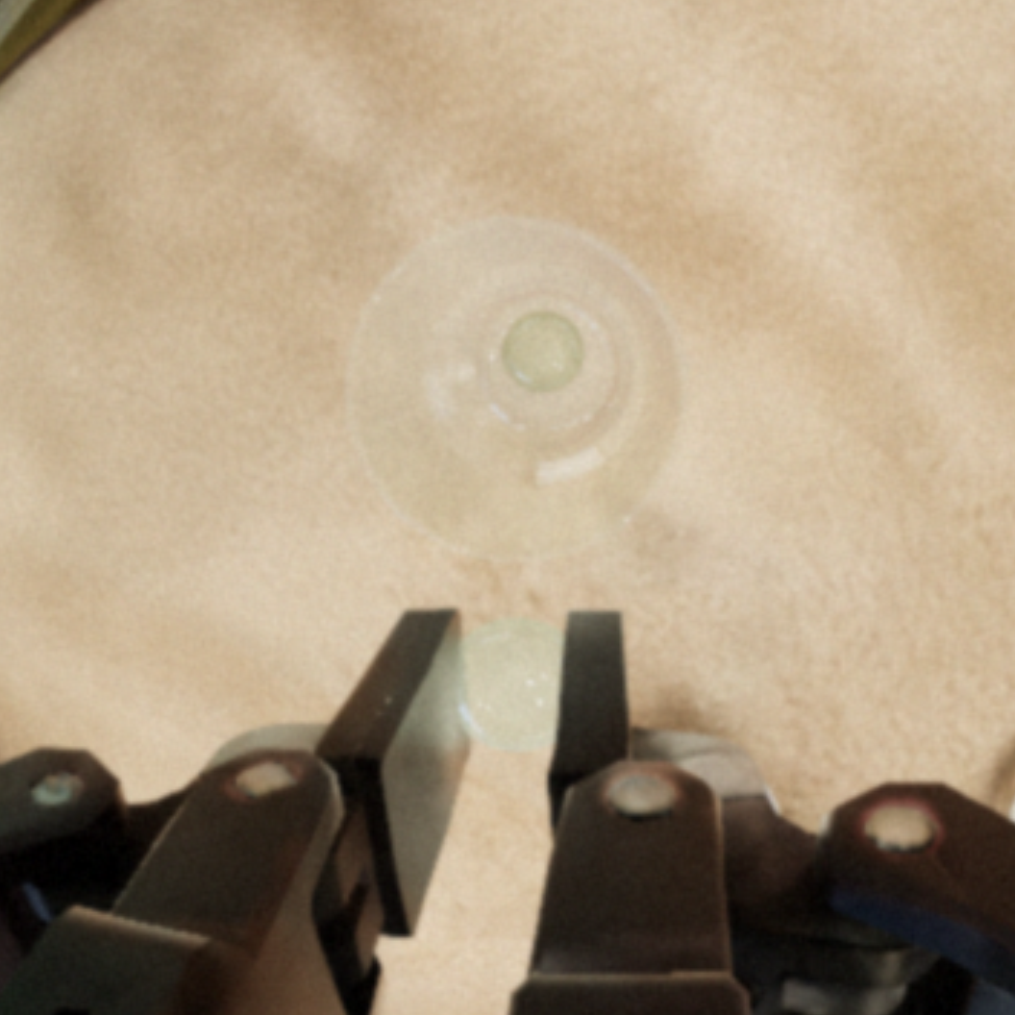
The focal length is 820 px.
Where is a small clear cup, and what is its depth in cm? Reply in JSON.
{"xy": [431, 451], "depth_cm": 14.0}
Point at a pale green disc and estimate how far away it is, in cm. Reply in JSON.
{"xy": [540, 353], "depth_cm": 16.1}
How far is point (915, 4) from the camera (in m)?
0.159
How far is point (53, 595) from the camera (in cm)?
18.8
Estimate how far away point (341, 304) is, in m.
0.173
